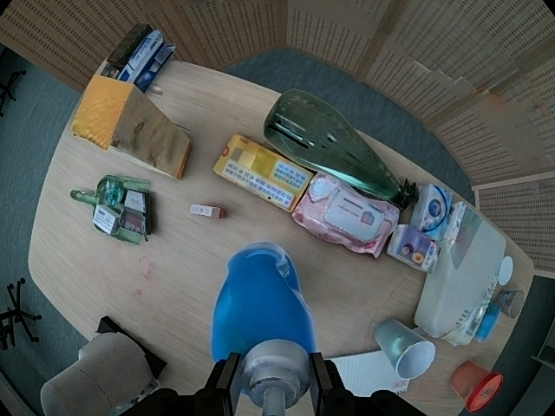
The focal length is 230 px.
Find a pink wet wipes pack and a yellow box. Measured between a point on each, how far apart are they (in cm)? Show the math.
Pink wet wipes pack: at (329, 195), depth ≈ 35.8 cm
Yellow box: at (286, 183), depth ≈ 36.6 cm
Difference in the image plane ≈ 6.9 cm
Depth difference = 36.6 − 35.8 = 0.8 cm
Straight-line distance = √(difference in the image plane² + depth difference²) = √(6.9² + 0.8²) = 6.9 cm
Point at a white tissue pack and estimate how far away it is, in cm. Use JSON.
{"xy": [437, 313], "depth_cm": 30.9}
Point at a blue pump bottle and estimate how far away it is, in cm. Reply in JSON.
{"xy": [267, 272], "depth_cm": 14.7}
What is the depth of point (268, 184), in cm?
36.6
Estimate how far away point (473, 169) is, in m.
1.029
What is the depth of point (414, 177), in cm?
38.9
